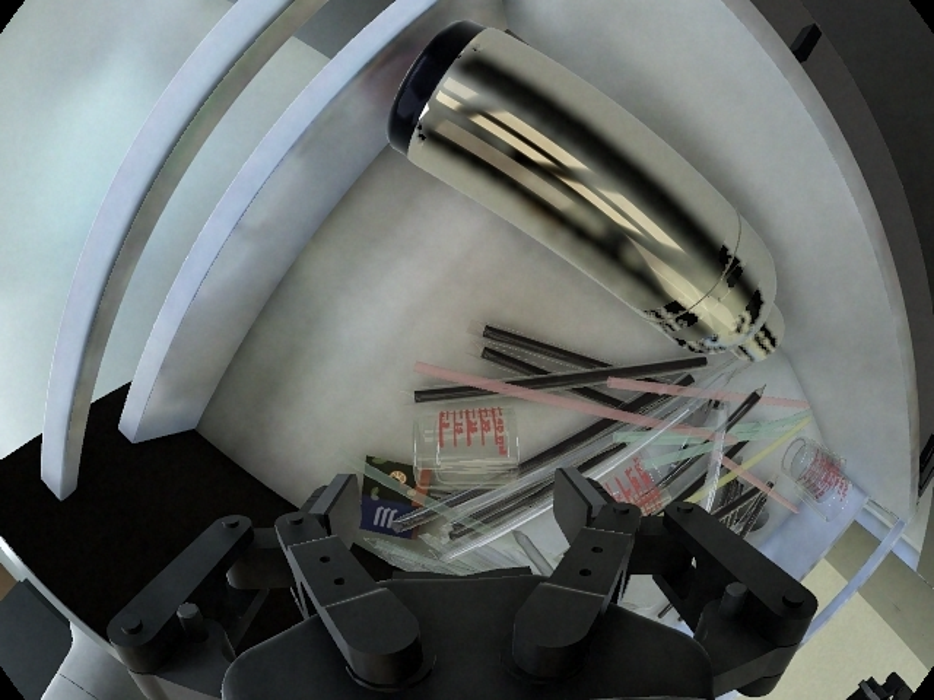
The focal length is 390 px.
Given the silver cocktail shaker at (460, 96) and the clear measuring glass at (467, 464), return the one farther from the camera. clear measuring glass
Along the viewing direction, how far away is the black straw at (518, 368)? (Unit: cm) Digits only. 20.6
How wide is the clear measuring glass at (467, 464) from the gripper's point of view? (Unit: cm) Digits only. 5.2
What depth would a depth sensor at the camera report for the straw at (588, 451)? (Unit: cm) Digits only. 21.2
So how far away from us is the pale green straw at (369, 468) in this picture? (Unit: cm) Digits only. 19.9
